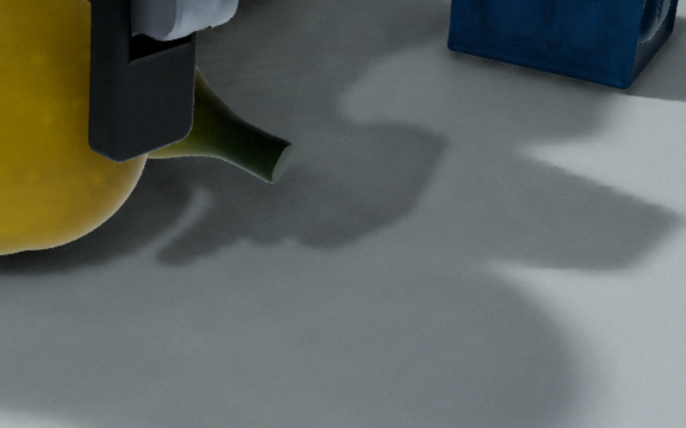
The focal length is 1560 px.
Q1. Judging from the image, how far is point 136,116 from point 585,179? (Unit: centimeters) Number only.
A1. 13.4

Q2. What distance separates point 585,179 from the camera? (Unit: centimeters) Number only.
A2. 38.0

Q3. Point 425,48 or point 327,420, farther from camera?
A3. point 425,48

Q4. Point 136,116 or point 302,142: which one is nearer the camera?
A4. point 136,116

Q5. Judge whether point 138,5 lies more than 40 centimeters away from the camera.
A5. no

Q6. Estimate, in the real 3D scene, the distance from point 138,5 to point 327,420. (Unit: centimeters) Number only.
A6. 8.1

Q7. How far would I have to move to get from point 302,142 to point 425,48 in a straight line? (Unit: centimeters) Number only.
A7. 7.9

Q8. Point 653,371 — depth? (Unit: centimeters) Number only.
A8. 30.5

